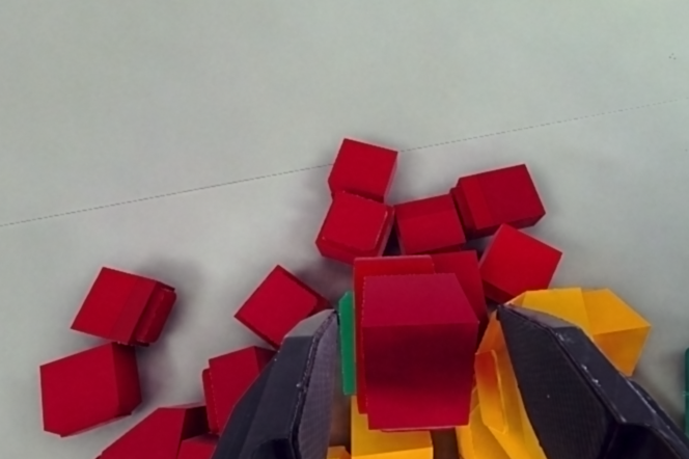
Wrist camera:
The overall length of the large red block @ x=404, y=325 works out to 2.0 in.
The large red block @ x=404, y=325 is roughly 1.2 in across.
